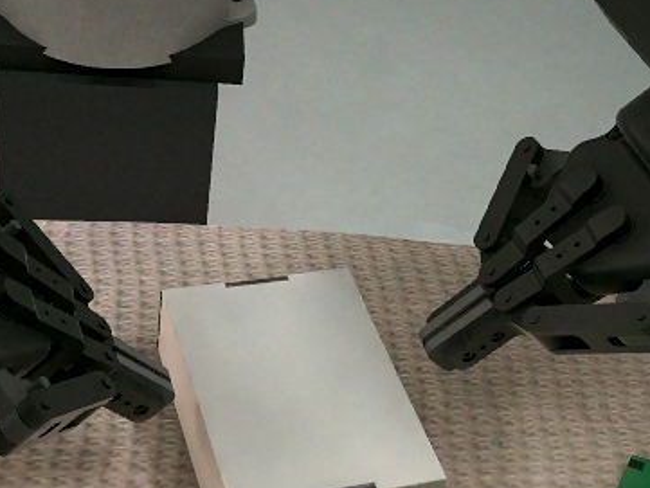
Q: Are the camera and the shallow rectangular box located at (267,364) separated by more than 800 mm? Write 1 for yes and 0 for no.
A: 0
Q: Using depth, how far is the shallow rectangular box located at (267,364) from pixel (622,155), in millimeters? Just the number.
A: 180
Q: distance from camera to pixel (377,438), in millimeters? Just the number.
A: 532
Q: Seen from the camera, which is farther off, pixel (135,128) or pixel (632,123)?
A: pixel (135,128)
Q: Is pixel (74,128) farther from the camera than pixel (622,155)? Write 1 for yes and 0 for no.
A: 1
